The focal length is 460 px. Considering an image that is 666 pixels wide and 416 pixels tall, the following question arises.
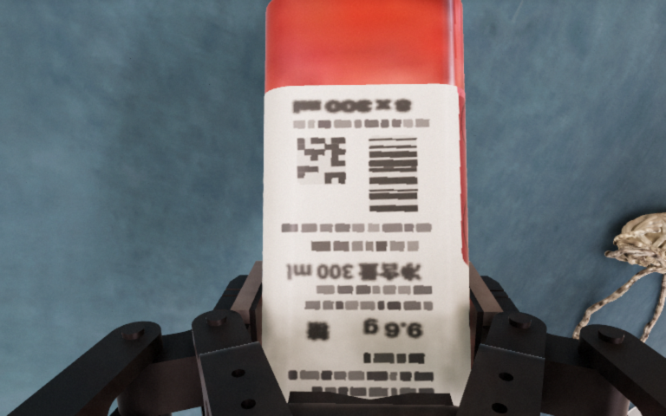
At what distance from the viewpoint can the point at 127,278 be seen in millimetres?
239

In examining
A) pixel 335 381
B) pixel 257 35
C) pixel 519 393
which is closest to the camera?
pixel 519 393

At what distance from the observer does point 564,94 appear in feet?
0.953

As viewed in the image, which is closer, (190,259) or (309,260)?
(309,260)

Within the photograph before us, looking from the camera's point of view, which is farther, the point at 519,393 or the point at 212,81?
the point at 212,81

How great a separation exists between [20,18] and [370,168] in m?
0.155

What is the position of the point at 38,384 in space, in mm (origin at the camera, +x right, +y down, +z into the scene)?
(-157, 94, 247)

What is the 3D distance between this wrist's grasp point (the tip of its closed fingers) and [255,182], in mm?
108

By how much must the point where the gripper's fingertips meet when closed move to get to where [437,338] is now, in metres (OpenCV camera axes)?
(0.017, 0.006, -0.038)

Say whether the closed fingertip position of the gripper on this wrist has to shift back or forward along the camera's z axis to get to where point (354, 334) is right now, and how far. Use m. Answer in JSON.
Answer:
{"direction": "back", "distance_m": 0.037}

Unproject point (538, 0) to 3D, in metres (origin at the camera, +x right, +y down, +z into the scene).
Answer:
(0.113, -0.115, 0.255)

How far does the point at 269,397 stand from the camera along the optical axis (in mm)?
78

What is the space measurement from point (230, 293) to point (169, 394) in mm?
36

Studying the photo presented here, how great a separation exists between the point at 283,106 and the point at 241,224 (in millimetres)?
135

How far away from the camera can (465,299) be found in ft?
0.398

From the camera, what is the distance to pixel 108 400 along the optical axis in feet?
0.298

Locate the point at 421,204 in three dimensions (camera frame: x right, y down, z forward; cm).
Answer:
(2.3, -0.1, 12.0)

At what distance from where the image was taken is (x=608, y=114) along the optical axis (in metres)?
0.312

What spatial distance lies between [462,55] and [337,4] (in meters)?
0.037

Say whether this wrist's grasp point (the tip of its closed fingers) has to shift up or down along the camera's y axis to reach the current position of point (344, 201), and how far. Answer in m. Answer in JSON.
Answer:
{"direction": "up", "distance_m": 0.029}

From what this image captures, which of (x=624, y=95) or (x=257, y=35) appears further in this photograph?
(x=624, y=95)

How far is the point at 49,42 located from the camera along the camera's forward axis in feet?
0.603

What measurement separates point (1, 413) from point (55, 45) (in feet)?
0.646

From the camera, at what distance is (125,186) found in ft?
0.717

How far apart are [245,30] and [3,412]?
0.775 feet

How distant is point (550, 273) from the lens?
364mm

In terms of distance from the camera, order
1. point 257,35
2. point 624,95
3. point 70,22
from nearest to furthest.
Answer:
point 70,22, point 257,35, point 624,95
